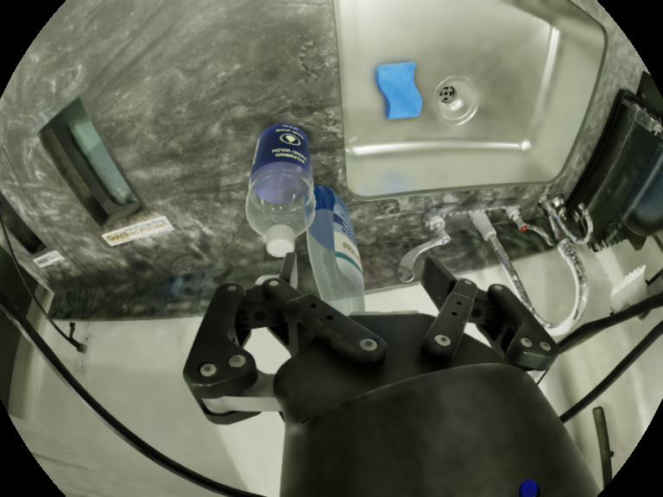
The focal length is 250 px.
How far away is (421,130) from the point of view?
459 mm

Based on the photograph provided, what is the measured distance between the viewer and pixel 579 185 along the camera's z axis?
1.334 ft

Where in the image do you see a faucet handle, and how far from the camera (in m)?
(409,273), 0.416 m

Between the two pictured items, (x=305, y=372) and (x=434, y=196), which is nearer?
(x=305, y=372)

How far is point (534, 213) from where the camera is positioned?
492mm

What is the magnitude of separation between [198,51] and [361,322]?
0.307m

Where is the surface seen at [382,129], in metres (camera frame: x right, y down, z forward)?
(0.100, -0.236, 0.453)

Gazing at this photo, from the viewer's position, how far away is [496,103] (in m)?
0.405

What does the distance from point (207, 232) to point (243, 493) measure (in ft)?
1.384

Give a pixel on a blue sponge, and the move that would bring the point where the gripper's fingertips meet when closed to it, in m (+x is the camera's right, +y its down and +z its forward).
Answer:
[396,98], offset (0.097, -0.276, 0.210)

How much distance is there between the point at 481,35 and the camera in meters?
0.288

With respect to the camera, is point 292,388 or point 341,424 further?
point 292,388

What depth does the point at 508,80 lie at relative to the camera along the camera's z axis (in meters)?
0.358

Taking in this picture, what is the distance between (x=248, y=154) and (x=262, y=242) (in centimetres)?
18.3

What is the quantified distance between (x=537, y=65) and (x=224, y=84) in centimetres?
62.6

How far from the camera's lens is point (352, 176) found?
44.0cm

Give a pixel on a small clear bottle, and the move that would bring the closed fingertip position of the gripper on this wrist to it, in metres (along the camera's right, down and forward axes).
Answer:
(280,174), offset (-0.063, -0.070, 0.030)

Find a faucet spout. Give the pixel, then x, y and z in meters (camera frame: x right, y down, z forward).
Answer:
[557,328], at (0.319, 0.113, 0.239)

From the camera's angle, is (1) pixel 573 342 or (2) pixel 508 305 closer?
(1) pixel 573 342

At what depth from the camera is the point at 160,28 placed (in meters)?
0.150

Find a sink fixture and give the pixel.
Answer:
[546, 209]

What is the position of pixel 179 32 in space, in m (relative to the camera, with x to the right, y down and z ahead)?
(-0.165, -0.234, 0.162)
